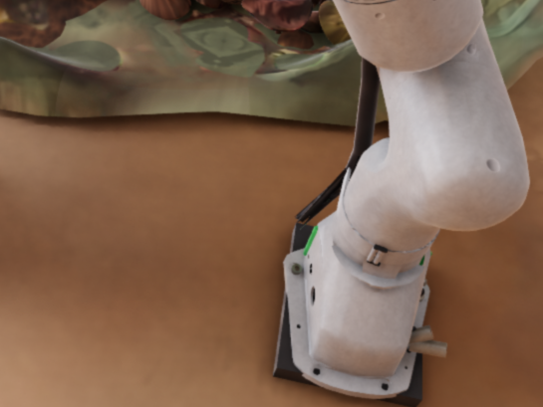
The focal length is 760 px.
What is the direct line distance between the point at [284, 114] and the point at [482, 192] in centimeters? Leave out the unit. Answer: 53.7
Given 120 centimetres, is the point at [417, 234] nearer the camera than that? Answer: Yes
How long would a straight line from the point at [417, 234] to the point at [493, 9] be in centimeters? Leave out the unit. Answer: 65.7
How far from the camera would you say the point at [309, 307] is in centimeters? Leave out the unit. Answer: 93.5
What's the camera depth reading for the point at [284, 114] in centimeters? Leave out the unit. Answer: 112.9
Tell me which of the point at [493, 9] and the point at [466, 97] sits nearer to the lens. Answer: point at [466, 97]
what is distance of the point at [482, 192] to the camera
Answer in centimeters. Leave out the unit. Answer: 63.0
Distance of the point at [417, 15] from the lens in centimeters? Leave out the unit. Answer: 55.9
